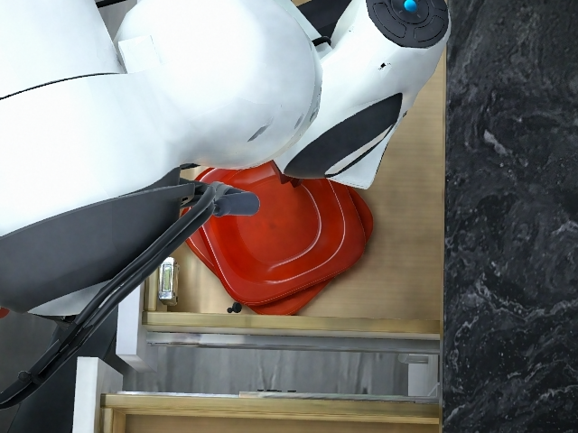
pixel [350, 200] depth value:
1.39 metres.
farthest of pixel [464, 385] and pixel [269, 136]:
Pixel [464, 385].
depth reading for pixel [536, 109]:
1.26 metres.
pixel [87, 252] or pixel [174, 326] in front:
Pixel [87, 252].
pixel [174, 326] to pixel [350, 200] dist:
0.22 metres.
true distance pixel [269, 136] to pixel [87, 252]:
0.16 metres.
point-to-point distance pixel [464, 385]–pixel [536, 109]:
0.26 metres.
